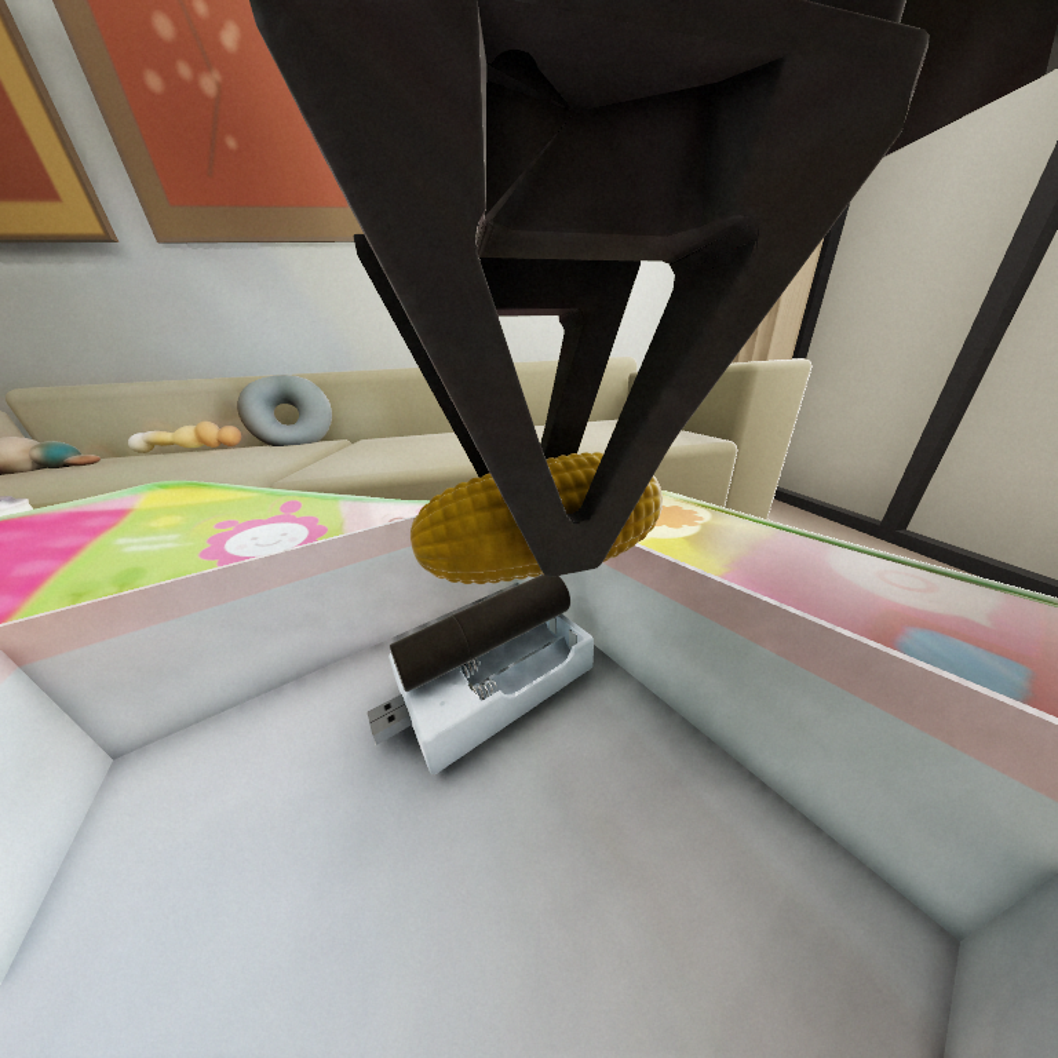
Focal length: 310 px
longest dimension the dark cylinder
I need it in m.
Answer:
0.074 meters.
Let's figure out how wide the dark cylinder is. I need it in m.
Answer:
0.019 meters.
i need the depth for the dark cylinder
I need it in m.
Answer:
0.127 meters.
